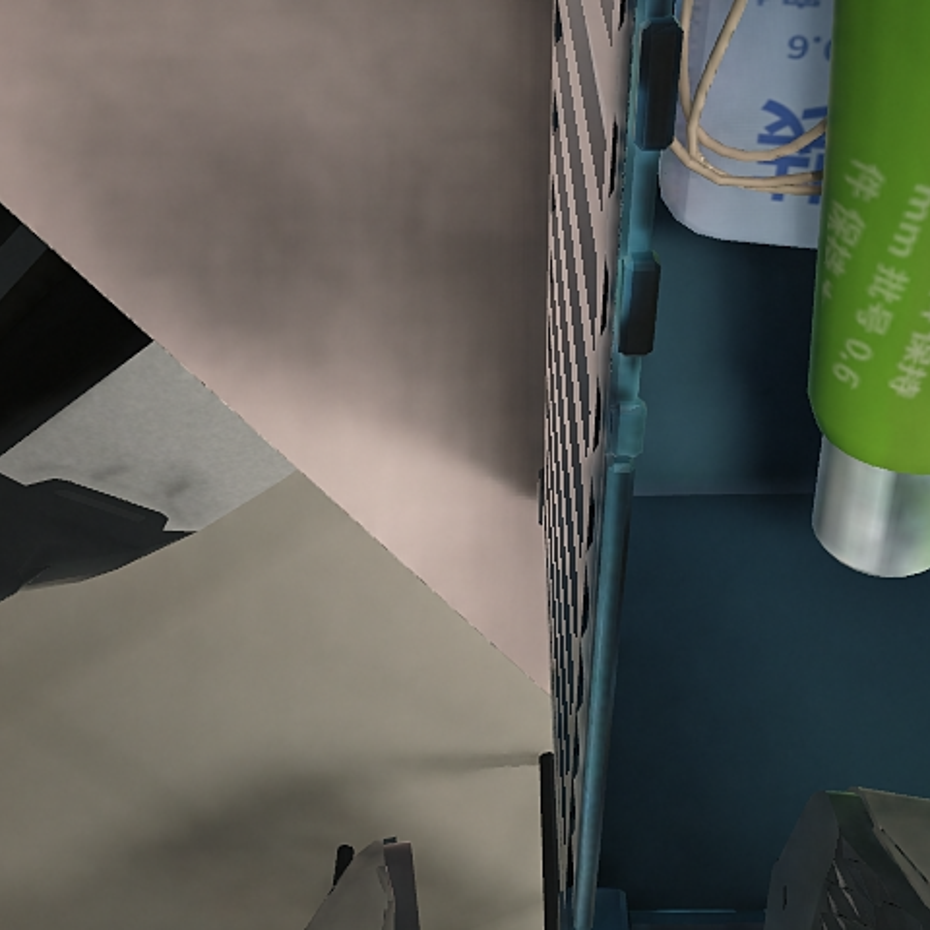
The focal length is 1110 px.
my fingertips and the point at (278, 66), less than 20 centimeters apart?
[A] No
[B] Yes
B
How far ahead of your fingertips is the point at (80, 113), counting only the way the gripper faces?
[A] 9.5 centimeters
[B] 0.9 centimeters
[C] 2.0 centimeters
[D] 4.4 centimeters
A
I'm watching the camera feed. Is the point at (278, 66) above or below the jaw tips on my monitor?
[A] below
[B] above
B
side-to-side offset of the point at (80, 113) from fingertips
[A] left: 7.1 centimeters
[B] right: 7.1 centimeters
A
